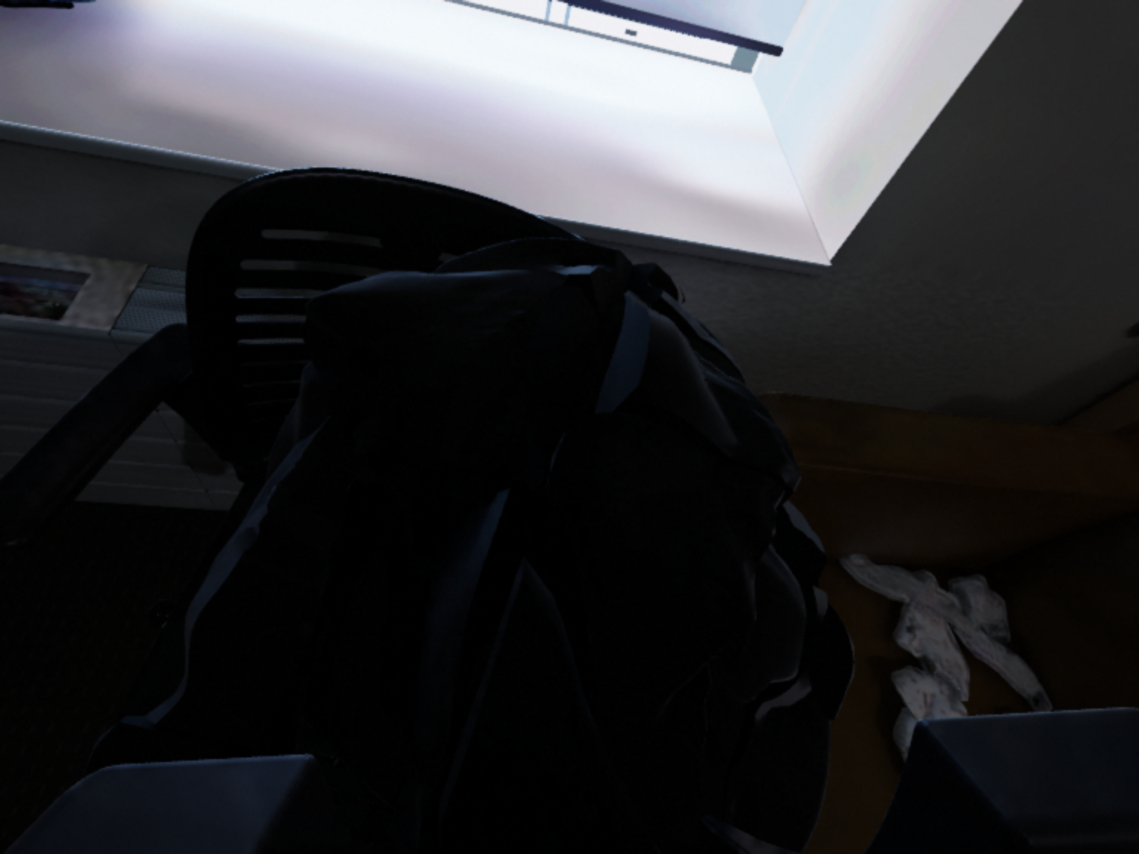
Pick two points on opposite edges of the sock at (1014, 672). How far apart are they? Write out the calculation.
Physical size ≈ 14.7 cm
Edge pixels: (974, 636), (1052, 707)
Apparent size = √((1052 − 974)² + (707 − 636)²) = 105 px
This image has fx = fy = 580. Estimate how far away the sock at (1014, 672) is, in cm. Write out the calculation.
Depth = focal length × physical size / apparent size = 580 × 14.7 / 105 = 81.2 cm
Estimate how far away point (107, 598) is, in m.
1.029
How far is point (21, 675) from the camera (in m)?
0.942
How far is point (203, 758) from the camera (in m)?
0.141
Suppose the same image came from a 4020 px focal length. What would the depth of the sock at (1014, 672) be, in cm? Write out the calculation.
Depth = focal length × physical size / apparent size = 4020 × 14.7 / 105 = 562.8 cm
